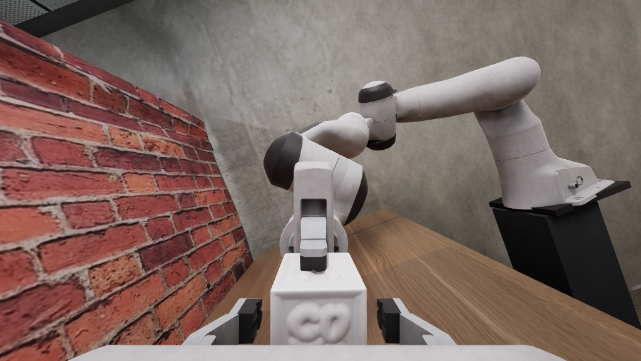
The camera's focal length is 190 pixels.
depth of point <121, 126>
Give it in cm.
roughly 54.8 cm
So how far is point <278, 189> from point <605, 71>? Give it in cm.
roughly 192.2 cm
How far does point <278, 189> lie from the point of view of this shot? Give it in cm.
roughly 106.1 cm
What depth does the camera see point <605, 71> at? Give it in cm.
roughly 104.2 cm
